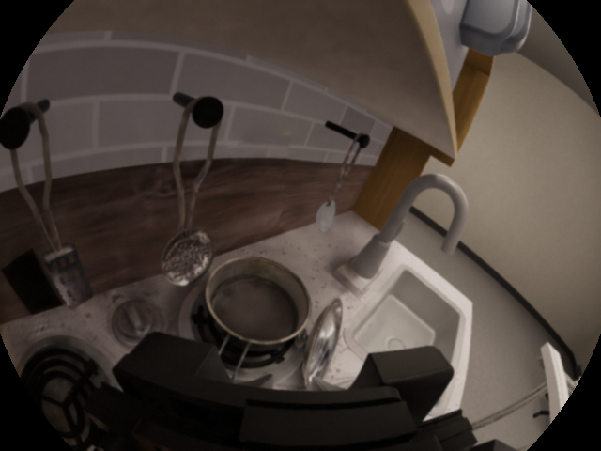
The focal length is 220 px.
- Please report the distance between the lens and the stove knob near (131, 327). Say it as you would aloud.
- one hundred forty-one millimetres
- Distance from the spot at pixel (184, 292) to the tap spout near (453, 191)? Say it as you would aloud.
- three hundred twenty-six millimetres
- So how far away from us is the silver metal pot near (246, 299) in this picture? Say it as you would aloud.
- two hundred ten millimetres
